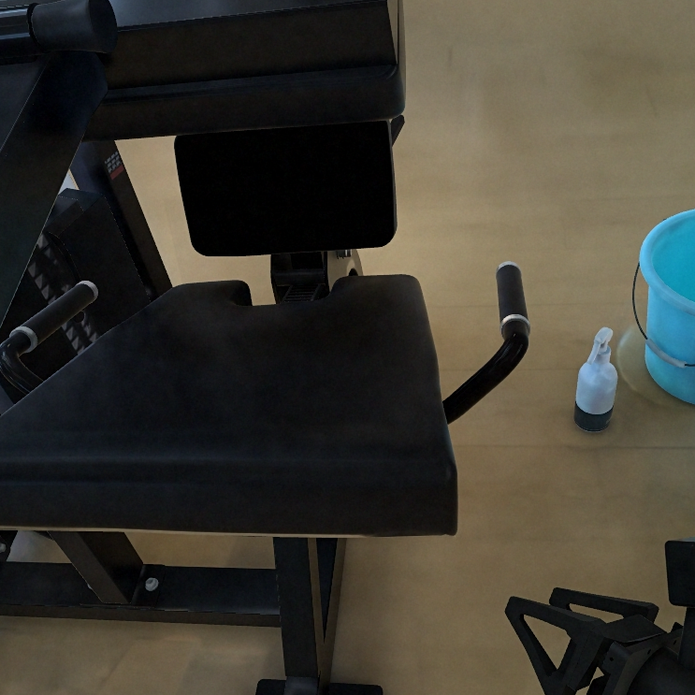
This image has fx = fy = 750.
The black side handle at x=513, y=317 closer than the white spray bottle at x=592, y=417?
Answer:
Yes.
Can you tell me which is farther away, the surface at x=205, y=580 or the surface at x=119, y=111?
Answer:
The surface at x=205, y=580.
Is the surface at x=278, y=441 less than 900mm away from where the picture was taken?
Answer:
Yes.
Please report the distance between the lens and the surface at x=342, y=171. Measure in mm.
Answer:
1032mm.
